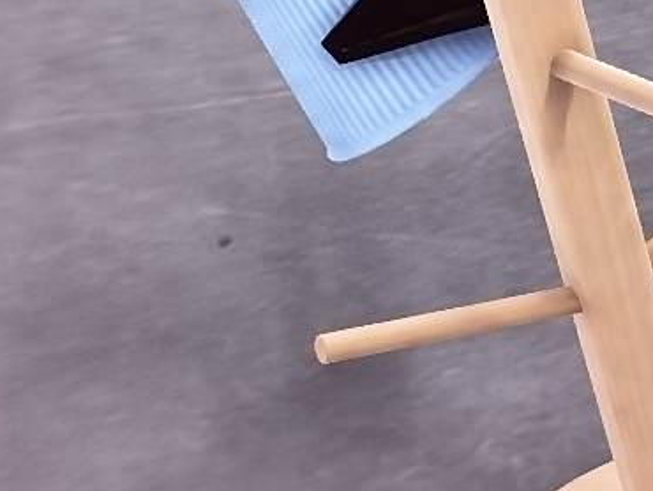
Tell me if the surface at <546, 184> is beyond 10 ft from the camera. Answer yes or no.
no
Compute the depth of the surface at <406, 472> in camera coordinates. Give it in feet. Digits only.
4.8
I want to know how far the surface at <450, 228> is from the surface at <546, 184>. Give it in feet. Digits only.
1.1
The surface at <450, 228>: less than 2.3 ft from camera? Answer yes or no.
no
